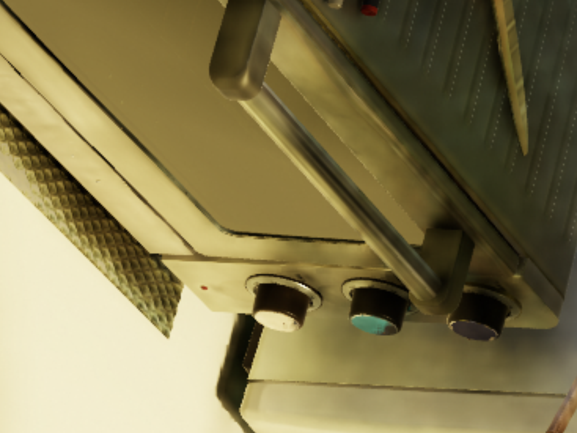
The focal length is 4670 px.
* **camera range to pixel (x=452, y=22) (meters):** 2.40
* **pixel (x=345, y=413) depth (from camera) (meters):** 2.66
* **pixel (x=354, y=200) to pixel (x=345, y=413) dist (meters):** 0.34
